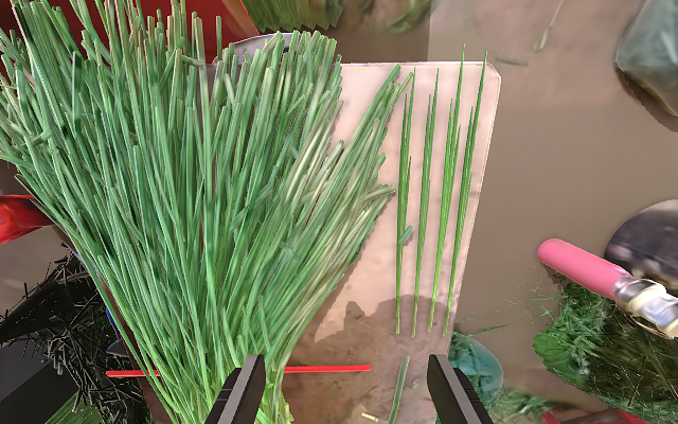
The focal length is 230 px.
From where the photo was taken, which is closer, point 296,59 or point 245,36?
point 296,59

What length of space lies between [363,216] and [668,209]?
0.833 metres

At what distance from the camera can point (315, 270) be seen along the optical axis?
229mm

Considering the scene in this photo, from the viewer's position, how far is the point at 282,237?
0.729 feet

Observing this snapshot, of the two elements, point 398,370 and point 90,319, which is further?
point 90,319

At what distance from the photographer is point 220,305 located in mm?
210

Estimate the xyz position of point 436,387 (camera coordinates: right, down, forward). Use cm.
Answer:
(4.7, 8.3, 10.7)

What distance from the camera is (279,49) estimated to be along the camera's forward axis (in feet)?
0.614

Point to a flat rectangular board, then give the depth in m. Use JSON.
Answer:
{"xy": [362, 299], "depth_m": 0.281}

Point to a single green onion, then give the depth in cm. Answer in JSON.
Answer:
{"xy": [424, 218], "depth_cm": 24.7}

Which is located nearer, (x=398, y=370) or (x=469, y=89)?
(x=469, y=89)

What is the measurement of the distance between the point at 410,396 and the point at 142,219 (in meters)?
0.409

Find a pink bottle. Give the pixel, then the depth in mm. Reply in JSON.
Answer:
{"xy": [590, 267], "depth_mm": 493}

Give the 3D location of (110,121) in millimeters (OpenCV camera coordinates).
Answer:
(-172, -68, 170)

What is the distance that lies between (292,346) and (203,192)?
17.9 centimetres

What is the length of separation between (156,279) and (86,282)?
0.349 metres

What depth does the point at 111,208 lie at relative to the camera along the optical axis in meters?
0.186

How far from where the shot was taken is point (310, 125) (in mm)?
207

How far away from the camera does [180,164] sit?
0.181m

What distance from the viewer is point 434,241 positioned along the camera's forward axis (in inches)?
10.19
